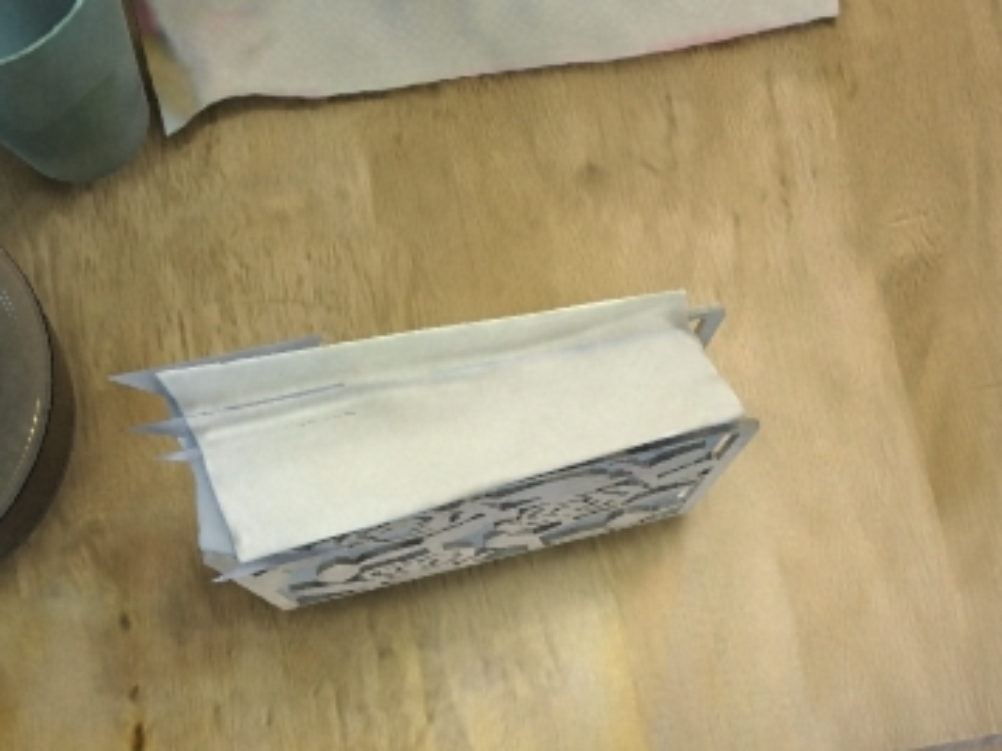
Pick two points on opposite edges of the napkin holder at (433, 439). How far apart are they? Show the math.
Physical span ≈ 14.1 cm
Edge pixels: (197, 488), (721, 380)
Apparent span = √((721 − 197)² + (488 − 380)²) = 535 px
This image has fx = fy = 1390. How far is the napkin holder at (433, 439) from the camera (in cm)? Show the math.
Distance = focal length × physical span / apparent span = 1390 × 14.1 / 535 = 36.6 cm
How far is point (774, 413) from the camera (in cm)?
54.5
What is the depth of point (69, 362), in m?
0.555
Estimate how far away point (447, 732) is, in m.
0.518
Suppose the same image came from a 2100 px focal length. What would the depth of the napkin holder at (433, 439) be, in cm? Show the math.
Distance = focal length × physical span / apparent span = 2100 × 14.1 / 535 = 55.3 cm
